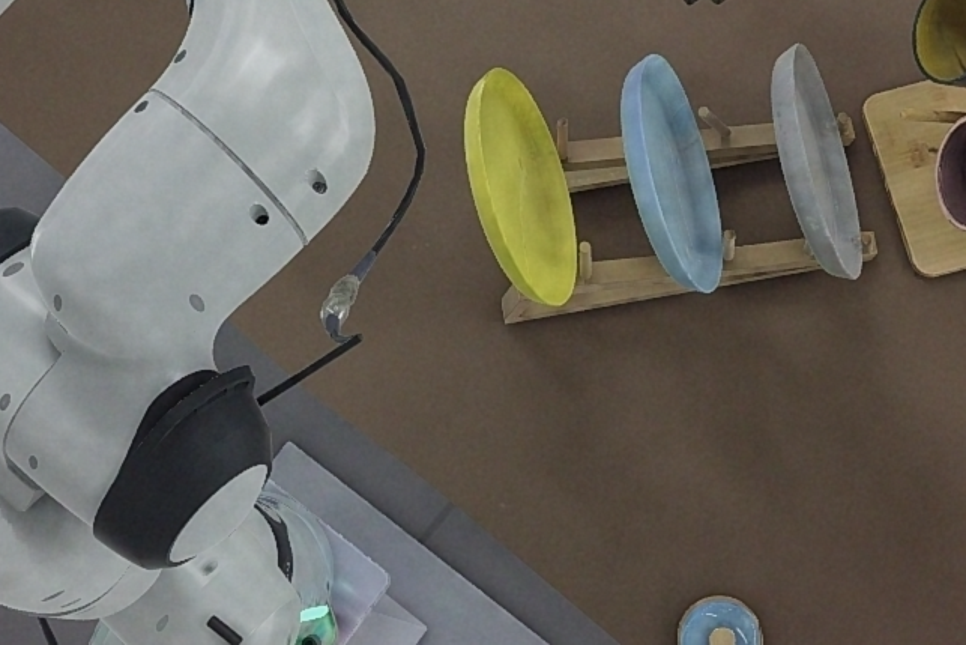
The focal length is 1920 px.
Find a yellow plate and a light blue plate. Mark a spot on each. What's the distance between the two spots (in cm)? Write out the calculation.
Yellow plate: pixel (514, 196), depth ≈ 143.5 cm
Light blue plate: pixel (678, 244), depth ≈ 144.9 cm
Gap across the image ≈ 12.9 cm
Depth gap = 144.9 − 143.5 = 1.4 cm
Straight-line distance = √(gap across the image² + depth gap²) = √(12.9² + 1.4²) = 13.0 cm
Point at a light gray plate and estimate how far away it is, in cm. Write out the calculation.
Pixel: (806, 104)
Edge pixels: (786, 51), (842, 276)
Size in pixels = √((842 − 786)² + (276 − 51)²) = 232 px
Physical size ≈ 17.2 cm
Distance from the camera = focal length × physical size ÷ size in pixels = 1920 × 17.2 ÷ 232 = 142.3 cm
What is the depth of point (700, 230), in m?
1.513
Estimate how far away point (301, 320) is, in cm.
158.4
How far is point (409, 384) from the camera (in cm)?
156.1
